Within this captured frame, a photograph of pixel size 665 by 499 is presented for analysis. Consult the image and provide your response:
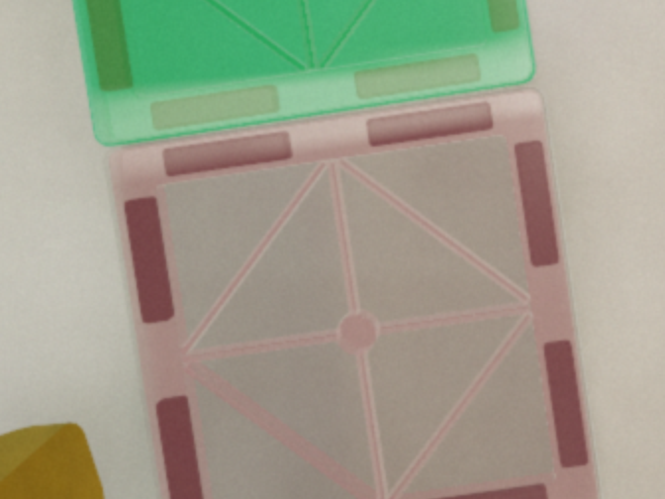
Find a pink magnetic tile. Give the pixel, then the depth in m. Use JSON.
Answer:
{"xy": [418, 371], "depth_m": 0.145}

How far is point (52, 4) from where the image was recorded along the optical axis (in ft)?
0.503

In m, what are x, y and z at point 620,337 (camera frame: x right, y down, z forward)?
(0.051, 0.016, 0.144)

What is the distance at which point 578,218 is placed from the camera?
142mm

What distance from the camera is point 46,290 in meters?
0.162

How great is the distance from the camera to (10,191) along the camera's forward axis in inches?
6.31

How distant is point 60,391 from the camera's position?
165mm

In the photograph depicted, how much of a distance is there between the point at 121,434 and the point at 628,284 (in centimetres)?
9.3

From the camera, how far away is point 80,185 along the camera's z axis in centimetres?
15.8

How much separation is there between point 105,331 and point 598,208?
0.089 meters

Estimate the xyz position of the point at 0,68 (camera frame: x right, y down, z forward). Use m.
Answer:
(-0.056, -0.032, 0.157)

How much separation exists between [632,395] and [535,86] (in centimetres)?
5.7

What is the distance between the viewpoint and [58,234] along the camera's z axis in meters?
0.160

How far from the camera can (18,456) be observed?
0.091m
